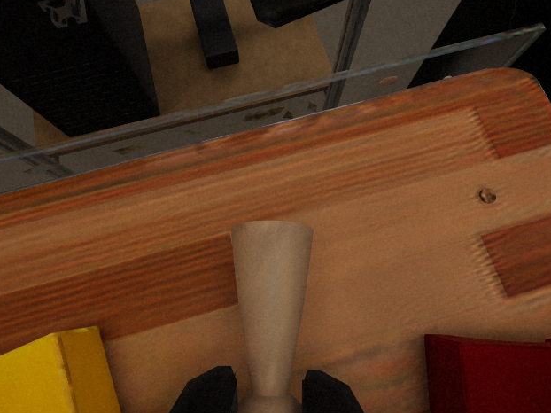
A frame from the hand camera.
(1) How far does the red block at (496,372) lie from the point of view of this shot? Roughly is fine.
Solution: 11cm
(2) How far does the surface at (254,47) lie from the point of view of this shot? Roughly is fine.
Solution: 62cm
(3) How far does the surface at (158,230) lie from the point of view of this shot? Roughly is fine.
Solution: 15cm
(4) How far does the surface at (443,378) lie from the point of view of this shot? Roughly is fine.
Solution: 12cm
